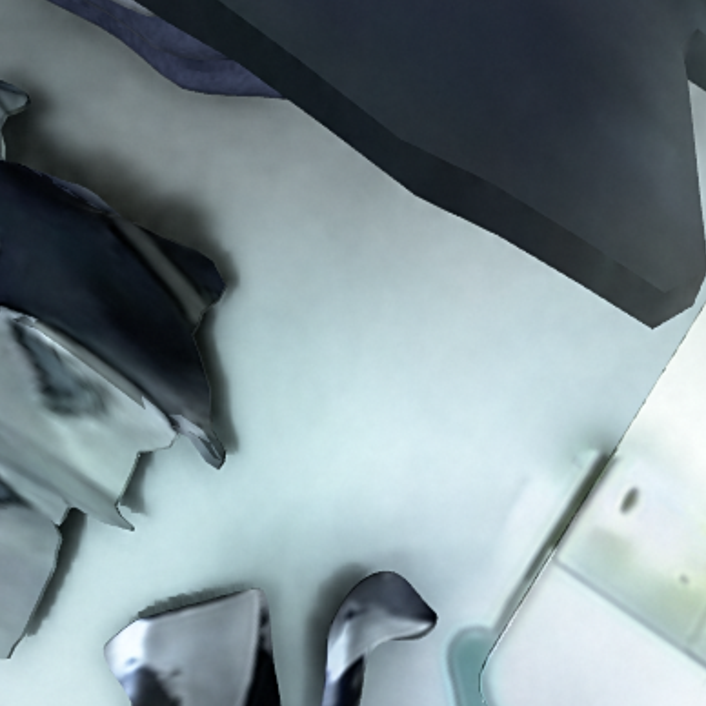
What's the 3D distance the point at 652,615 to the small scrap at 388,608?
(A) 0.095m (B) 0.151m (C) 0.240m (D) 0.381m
A
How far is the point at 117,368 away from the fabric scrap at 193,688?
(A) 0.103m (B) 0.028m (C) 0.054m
A
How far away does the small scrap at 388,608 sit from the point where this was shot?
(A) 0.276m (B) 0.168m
B
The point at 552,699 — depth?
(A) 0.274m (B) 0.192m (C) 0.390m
B
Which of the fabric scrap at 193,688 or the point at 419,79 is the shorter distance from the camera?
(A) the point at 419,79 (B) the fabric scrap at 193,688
A
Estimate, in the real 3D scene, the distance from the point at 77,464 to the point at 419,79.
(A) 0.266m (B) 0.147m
B
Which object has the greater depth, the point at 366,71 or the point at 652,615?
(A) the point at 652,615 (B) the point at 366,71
A
